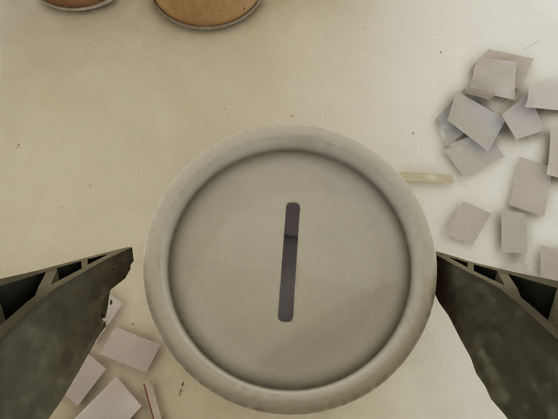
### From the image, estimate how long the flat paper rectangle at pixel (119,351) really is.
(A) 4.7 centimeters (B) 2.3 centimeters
B

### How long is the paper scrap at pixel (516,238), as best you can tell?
2.2 centimeters.

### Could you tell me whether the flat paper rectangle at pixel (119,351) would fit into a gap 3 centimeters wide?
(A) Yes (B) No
A

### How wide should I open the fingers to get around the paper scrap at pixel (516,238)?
1.3 centimeters.

